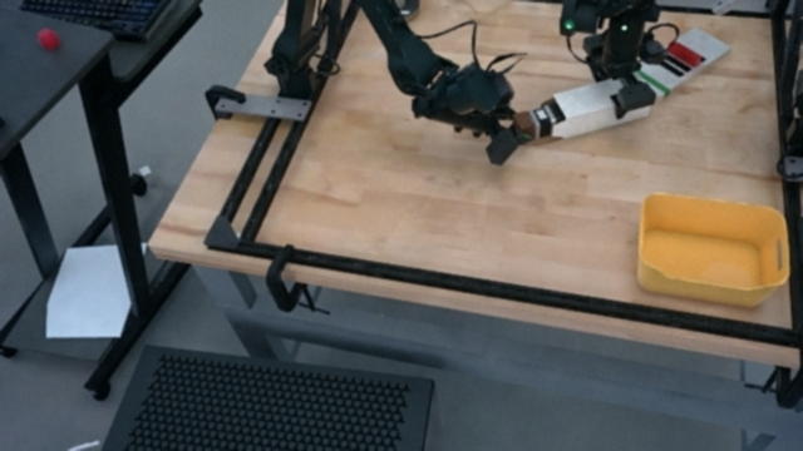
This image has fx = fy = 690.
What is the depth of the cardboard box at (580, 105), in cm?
121.5
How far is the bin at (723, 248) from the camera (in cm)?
103.2
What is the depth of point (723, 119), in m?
1.228
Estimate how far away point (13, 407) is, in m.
1.969
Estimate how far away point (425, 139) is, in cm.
127.4
